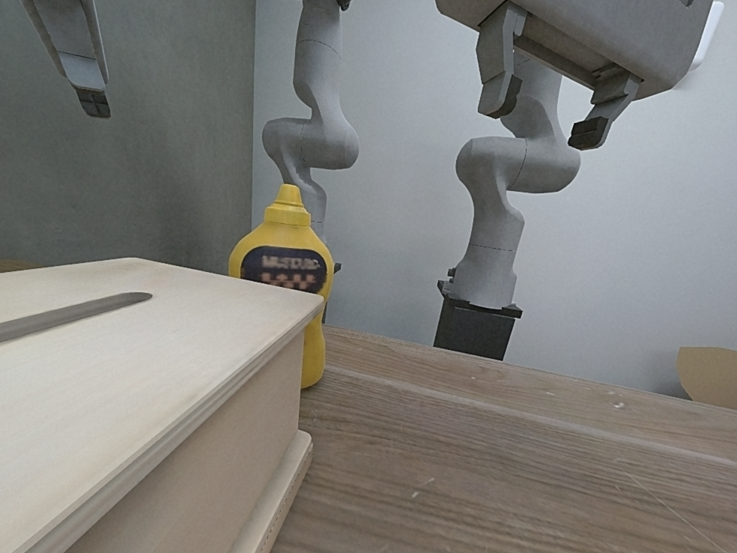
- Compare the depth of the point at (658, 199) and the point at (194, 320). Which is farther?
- The point at (658, 199)
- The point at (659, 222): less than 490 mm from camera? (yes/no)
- No
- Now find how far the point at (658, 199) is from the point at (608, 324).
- 537 mm
